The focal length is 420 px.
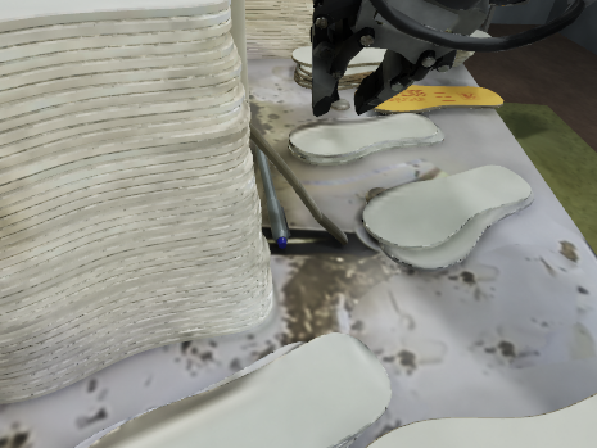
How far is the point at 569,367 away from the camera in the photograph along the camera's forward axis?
26.0 cm

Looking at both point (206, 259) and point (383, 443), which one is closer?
point (383, 443)

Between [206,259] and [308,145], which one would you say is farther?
[308,145]

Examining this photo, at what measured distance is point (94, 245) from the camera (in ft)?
0.677

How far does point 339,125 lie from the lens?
442 mm

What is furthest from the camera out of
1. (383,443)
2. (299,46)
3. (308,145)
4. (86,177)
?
(299,46)

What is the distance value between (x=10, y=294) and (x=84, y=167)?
66 millimetres

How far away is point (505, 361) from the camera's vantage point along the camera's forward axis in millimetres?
261

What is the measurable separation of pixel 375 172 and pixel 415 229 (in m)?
0.090

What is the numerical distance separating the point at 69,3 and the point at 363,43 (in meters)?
0.149

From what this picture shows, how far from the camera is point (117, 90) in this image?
0.179m

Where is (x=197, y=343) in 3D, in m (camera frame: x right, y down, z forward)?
(-0.061, 0.072, 0.257)

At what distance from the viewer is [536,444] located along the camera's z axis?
0.173 metres

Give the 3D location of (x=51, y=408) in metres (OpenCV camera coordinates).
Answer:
(-0.129, 0.097, 0.225)

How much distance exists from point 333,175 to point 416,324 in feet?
0.548

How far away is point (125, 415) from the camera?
225 millimetres

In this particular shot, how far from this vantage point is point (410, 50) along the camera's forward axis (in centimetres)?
25.3
